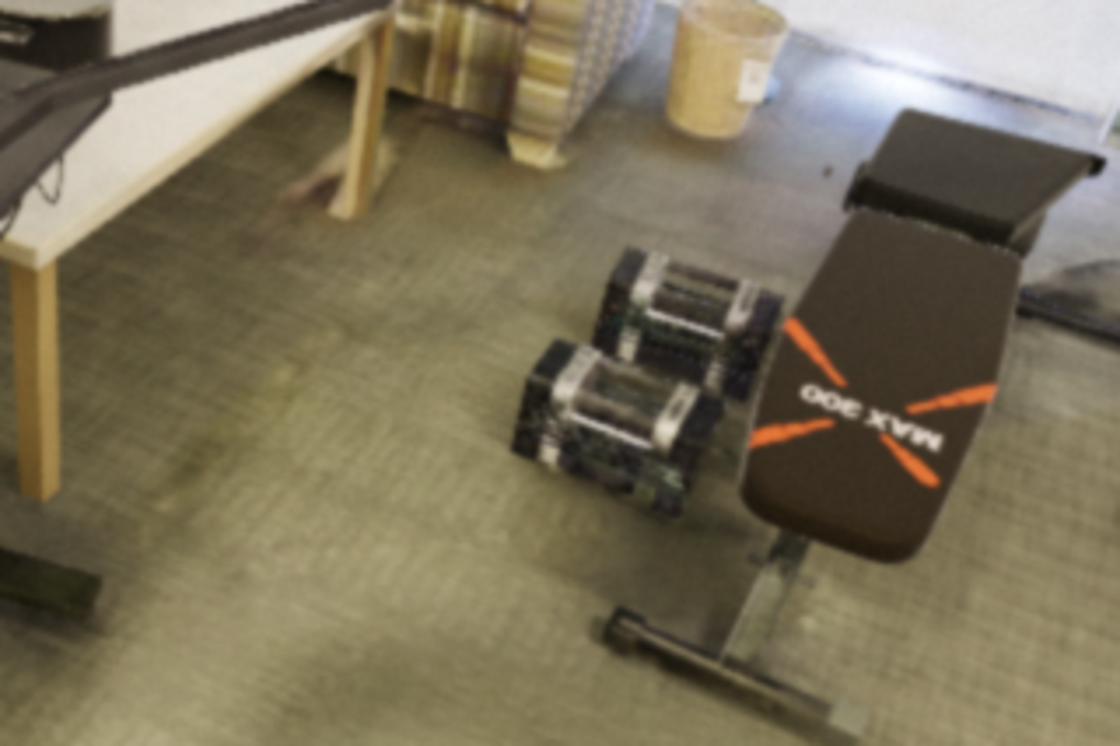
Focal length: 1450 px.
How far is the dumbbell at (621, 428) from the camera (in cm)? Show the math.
Physical size ~ 31.2 cm
Edges: (525, 390), (706, 462)
Size in the image = sqrt((706 - 525)**2 + (462 - 390)**2) = 195 px
Distance from the camera = focal length * physical size / size in the image = 1450 * 31.2 / 195 = 232.0 cm
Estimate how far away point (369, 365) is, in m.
2.555
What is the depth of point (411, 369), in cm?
256.3
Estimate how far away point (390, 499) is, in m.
2.301
